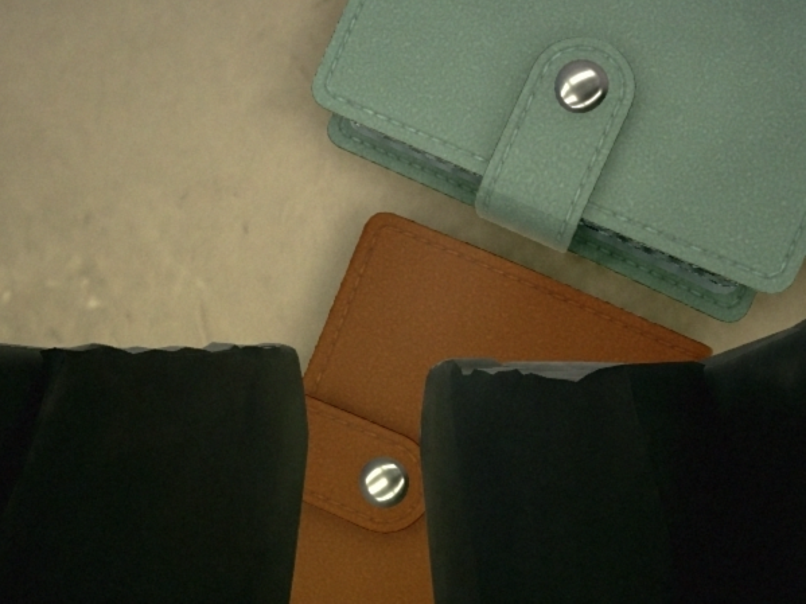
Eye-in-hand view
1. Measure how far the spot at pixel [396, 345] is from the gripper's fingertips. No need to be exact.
11 cm
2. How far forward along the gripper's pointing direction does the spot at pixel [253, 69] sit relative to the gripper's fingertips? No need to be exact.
15 cm
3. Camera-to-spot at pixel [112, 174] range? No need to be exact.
25 cm
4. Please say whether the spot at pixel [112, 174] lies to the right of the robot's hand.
no
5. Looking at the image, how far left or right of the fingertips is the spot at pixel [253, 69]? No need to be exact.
left: 3 cm
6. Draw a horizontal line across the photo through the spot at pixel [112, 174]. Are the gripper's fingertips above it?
no
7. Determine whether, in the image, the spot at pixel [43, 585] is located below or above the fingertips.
below
